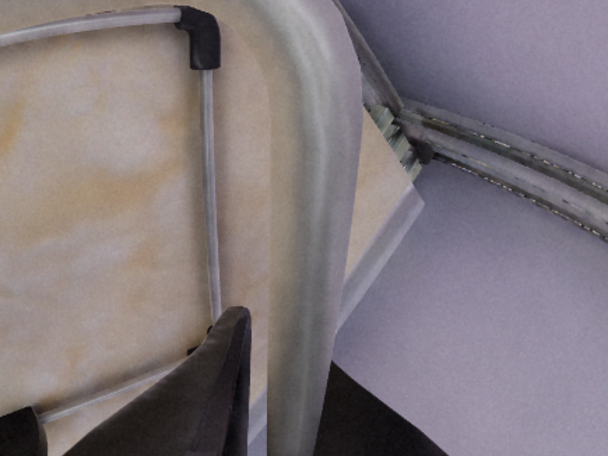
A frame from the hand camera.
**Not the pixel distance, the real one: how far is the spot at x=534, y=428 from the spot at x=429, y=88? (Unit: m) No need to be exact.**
0.23 m

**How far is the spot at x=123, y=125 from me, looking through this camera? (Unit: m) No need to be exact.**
0.12 m

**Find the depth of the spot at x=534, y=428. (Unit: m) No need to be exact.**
0.18 m

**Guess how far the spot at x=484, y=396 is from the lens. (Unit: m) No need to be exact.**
0.21 m

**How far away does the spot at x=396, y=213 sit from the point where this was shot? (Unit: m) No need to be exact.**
0.26 m

